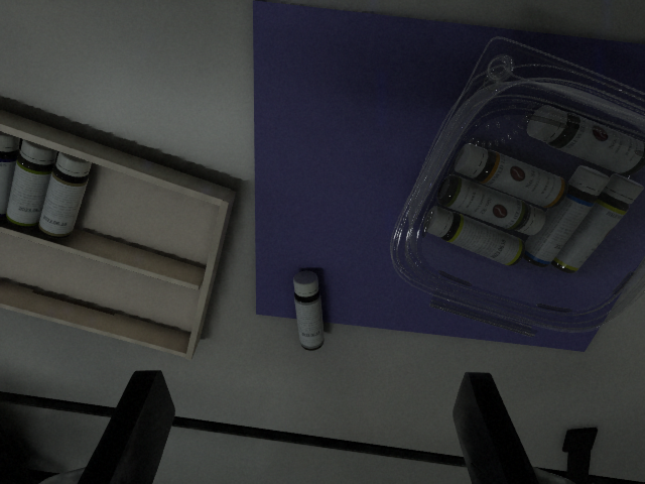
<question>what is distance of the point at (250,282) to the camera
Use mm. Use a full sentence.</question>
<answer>The photo places the point at (250,282) at a depth of 357 millimetres.</answer>
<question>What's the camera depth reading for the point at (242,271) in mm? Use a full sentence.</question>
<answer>Seen from the camera, the point at (242,271) lies at a depth of 351 millimetres.</answer>
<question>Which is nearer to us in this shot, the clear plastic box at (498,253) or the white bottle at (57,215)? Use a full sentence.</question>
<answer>Between the clear plastic box at (498,253) and the white bottle at (57,215), the one that comes first in depth is the clear plastic box.</answer>
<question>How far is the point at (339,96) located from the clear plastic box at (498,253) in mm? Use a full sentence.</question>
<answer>The distance separating the point at (339,96) and the clear plastic box at (498,253) is roughly 152 millimetres.</answer>
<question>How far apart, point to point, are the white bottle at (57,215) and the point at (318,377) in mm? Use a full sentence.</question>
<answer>The 3D distance between the white bottle at (57,215) and the point at (318,377) comes to 289 millimetres.</answer>
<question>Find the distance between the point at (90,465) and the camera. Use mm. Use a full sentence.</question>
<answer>The distance between the camera and the point at (90,465) comes out to 85 millimetres.</answer>
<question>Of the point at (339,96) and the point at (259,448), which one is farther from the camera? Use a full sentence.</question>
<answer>Out of the point at (259,448) and the point at (339,96), the one further from the camera is the point at (259,448).</answer>
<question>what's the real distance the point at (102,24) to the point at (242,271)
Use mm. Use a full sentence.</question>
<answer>The actual distance between the point at (102,24) and the point at (242,271) is close to 210 millimetres.</answer>
